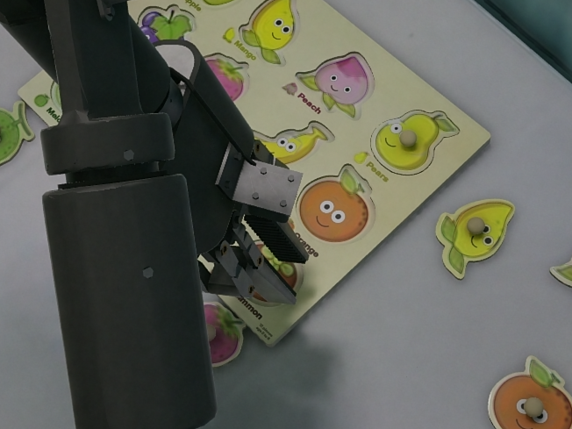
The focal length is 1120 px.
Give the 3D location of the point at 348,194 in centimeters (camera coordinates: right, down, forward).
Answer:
(4.6, -1.5, 81.1)

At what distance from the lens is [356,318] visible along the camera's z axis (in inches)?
30.47

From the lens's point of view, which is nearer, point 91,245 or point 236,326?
point 91,245

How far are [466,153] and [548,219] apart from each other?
0.076m

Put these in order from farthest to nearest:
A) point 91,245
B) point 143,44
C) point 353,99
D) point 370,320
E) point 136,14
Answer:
1. point 136,14
2. point 353,99
3. point 370,320
4. point 143,44
5. point 91,245

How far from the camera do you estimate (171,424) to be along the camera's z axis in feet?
1.430

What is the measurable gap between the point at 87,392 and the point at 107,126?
0.105 metres

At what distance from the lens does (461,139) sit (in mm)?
813

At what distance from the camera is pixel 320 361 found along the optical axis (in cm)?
76.4

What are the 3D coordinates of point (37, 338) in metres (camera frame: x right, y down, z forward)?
(-0.178, 0.089, 0.797)

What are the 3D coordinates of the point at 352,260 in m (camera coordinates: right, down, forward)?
(0.047, 0.032, 0.785)

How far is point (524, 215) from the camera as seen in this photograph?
79.1 cm

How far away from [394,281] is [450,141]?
113 millimetres

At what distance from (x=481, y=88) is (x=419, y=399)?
0.244m

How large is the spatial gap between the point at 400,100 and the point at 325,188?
8.8cm

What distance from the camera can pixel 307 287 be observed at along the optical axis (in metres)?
0.781

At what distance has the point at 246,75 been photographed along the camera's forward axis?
0.865 metres

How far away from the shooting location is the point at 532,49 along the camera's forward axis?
2.901ft

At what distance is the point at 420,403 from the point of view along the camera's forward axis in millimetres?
743

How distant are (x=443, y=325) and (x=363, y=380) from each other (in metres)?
0.067

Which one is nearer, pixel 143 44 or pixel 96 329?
pixel 96 329

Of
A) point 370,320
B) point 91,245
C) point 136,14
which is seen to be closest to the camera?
point 91,245
